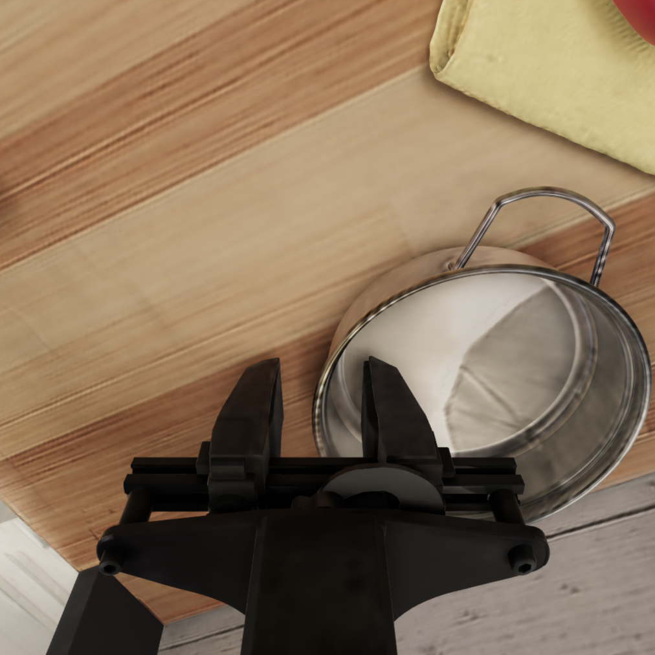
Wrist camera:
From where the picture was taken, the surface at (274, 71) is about 153 mm away.
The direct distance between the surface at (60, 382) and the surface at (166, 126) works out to 97 mm.
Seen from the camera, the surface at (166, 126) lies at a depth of 159 mm.
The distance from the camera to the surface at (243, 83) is 154 mm.
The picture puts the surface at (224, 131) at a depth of 160 mm.
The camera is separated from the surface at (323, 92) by 155 mm.
